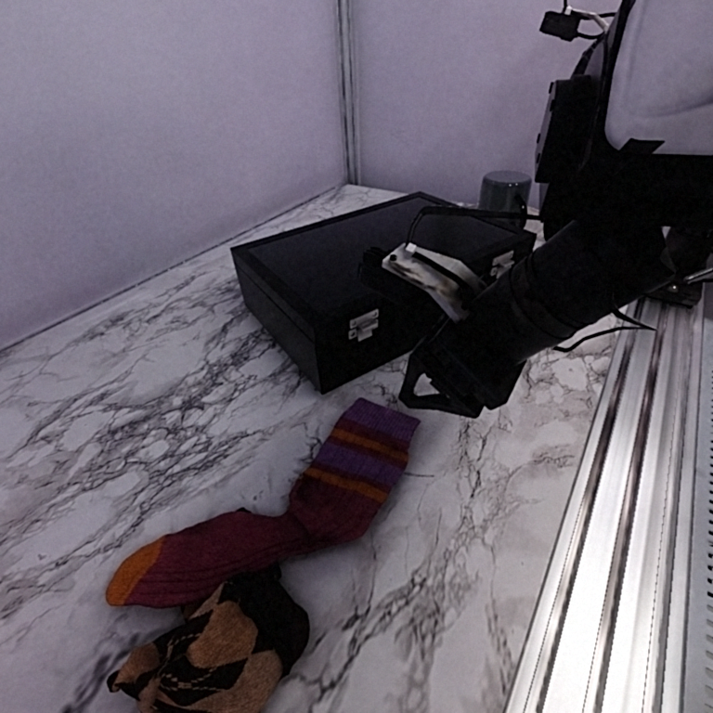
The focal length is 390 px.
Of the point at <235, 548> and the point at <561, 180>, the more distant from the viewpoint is the point at <235, 548>.
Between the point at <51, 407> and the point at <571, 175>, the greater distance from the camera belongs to the point at <51, 407>.
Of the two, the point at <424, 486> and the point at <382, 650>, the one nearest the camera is the point at <382, 650>.
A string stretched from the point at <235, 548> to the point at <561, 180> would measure 13.3 inches.
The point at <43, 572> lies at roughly 12.7 inches from the camera.
